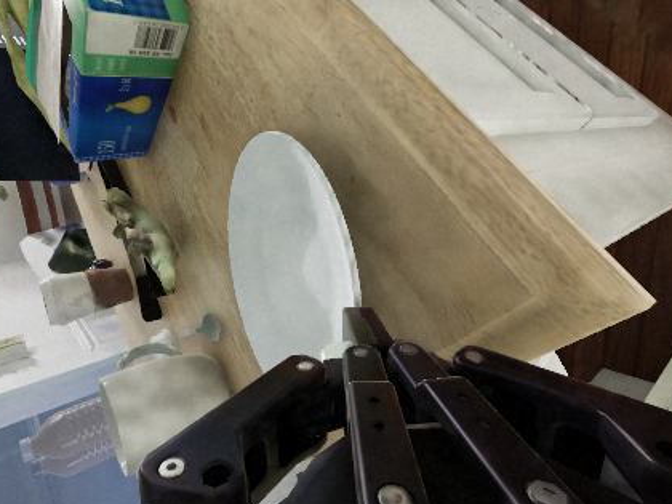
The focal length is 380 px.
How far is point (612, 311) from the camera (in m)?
0.127
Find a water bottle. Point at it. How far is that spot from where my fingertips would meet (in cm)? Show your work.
Where the fingertips would meet: pixel (357, 324), depth ≈ 16.7 cm
Water bottle: pixel (69, 428), depth ≈ 52.0 cm
Forward = object depth − fingertip depth = 52.0 − 16.7 = 35.3 cm
Right of the fingertips ≈ -32.4 cm
Down from the fingertips ≈ 20.3 cm
Distance = √(forward² + right² + down²) = √(35.3² + (-32.4)² + 20.3²) = 52.0 cm
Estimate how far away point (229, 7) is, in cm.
25.9
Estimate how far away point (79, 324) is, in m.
1.414
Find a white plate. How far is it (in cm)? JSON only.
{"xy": [284, 296], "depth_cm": 26.2}
